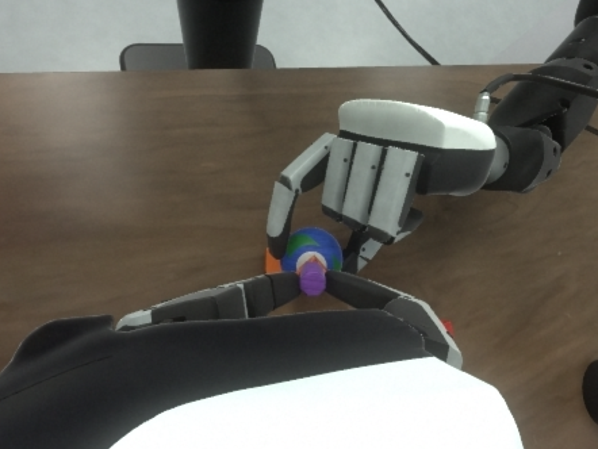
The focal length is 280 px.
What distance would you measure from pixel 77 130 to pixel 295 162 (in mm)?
206

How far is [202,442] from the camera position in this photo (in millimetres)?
40

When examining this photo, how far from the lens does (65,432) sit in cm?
3.9

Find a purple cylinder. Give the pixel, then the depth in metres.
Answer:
(309, 286), 0.156 metres

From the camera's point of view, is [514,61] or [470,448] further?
[514,61]

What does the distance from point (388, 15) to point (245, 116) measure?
27.1cm

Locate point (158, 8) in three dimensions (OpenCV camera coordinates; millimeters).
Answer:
(-531, -822, 1067)

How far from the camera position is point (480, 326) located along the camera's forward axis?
0.327 m

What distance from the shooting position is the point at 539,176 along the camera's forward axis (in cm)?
23.9

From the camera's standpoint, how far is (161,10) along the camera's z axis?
1069 millimetres

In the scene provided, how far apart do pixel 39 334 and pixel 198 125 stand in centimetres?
25.2

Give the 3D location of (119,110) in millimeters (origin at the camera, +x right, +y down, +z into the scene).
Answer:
(-165, -106, 262)

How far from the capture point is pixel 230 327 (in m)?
0.066

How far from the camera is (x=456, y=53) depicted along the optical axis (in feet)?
4.756

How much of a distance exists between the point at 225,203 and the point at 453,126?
20.1 cm

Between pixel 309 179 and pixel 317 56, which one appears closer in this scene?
pixel 309 179

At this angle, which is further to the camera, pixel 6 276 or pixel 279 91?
pixel 279 91

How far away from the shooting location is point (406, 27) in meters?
1.386
